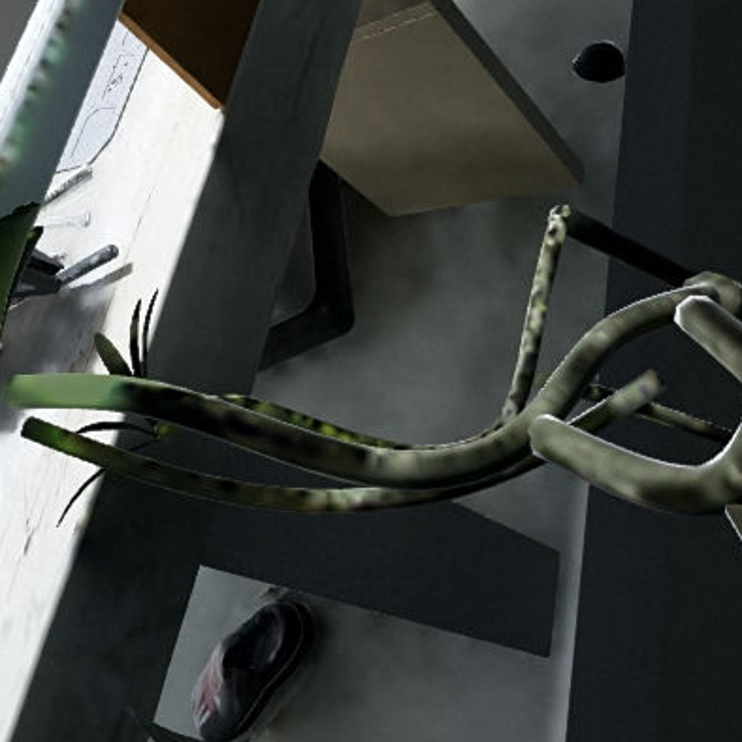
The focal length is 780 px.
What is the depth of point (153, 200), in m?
0.483
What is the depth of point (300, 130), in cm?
52.1
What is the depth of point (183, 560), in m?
0.431
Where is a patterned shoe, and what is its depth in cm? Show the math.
Pixel: (266, 654)
Edges: (197, 732), (301, 603)
Size in the image = √((301 − 197)² + (732 − 603)²) = 166 px
True size ≈ 20.8 cm
Depth = focal length × true size ÷ size in the image = 780 × 20.8 ÷ 166 = 97.7 cm
